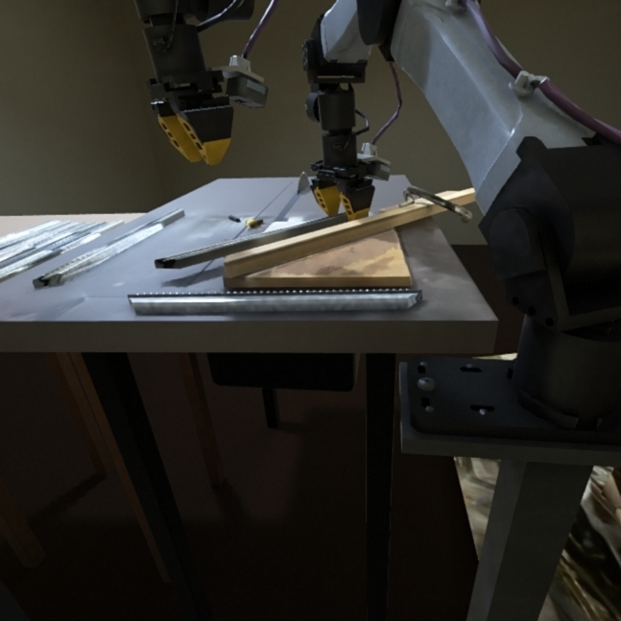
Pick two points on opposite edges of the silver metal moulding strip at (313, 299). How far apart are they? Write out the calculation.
Real size ≈ 31.9 cm
Endpoints: (129, 303), (421, 298)
Apparent size = √((421 − 129)² + (303 − 298)²) = 292 px
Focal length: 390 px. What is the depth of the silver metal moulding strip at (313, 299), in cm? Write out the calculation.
Depth = focal length × real size ÷ apparent size = 390 × 31.9 ÷ 292 = 42.6 cm
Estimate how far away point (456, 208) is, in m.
0.672
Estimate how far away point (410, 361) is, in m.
0.291
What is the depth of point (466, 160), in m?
0.273
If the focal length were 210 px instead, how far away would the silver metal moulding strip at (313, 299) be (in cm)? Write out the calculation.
Depth = focal length × real size ÷ apparent size = 210 × 31.9 ÷ 292 = 22.9 cm
